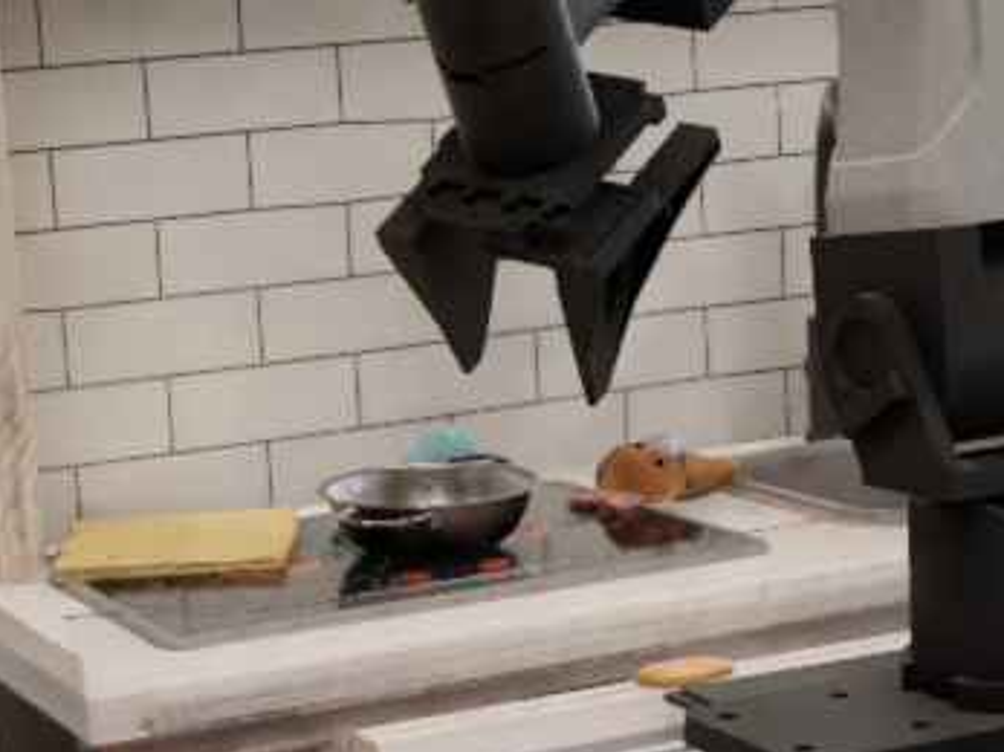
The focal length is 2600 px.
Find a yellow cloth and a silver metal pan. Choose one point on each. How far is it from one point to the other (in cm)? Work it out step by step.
Yellow cloth: pixel (140, 545), depth ≈ 116.5 cm
Silver metal pan: pixel (400, 498), depth ≈ 118.7 cm
Gap across the image ≈ 12.0 cm
Depth gap = 118.7 - 116.5 = 2.2 cm
Total distance = √(gap across the image² + depth gap²) = √(12.0² + 2.2²) = 12.2 cm
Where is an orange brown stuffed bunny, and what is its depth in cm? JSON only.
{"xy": [675, 478], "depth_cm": 121.9}
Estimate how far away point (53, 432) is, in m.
1.226
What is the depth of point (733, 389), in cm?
136.5
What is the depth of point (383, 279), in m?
1.278
